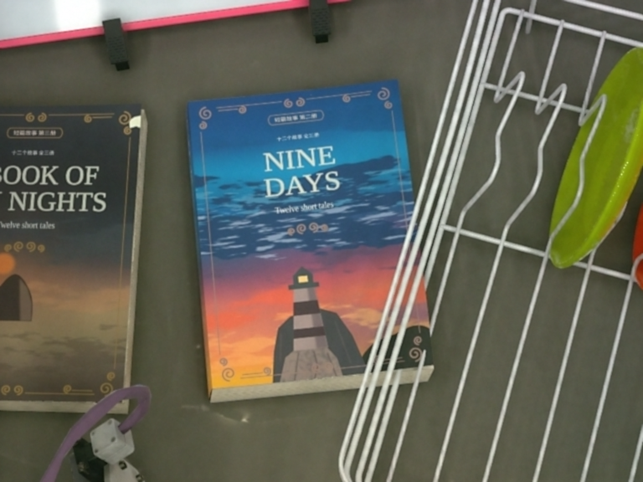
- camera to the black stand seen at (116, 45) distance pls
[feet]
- 4.3ft.
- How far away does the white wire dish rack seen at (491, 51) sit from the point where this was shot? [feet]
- 4.3ft.
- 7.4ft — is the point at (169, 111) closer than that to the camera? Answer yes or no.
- Yes.
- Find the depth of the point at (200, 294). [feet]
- 4.1ft.
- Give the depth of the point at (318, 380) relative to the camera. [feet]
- 4.0ft.
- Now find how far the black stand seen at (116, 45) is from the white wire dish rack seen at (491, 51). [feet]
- 0.9ft.
